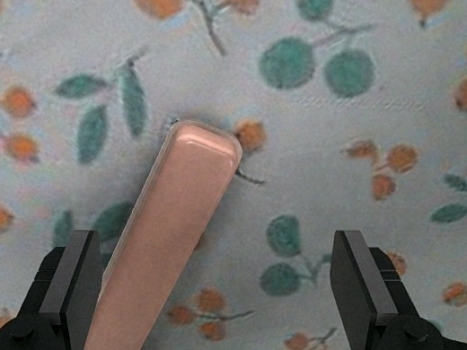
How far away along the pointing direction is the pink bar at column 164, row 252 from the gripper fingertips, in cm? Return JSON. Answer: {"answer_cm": 13.8}
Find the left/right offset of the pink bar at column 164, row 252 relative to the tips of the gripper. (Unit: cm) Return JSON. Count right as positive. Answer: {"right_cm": -3.1}
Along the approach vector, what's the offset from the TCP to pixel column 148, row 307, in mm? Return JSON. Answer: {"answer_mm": 137}
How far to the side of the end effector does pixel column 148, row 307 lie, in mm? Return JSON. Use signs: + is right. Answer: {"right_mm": -44}
